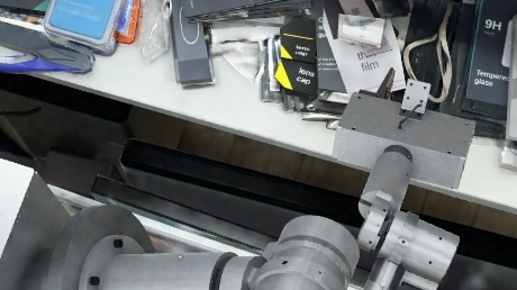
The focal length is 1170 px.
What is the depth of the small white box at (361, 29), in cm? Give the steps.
True span ≈ 6.9 cm
Opposite edges: (338, 25), (384, 34)
Span in pixels = √((384 - 338)² + (34 - 25)²) = 47 px
Depth = focal length × true span / span in pixels = 1170 × 6.9 / 47 = 171.8 cm
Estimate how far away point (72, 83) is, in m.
1.760
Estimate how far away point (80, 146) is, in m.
2.355
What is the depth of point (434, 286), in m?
1.215
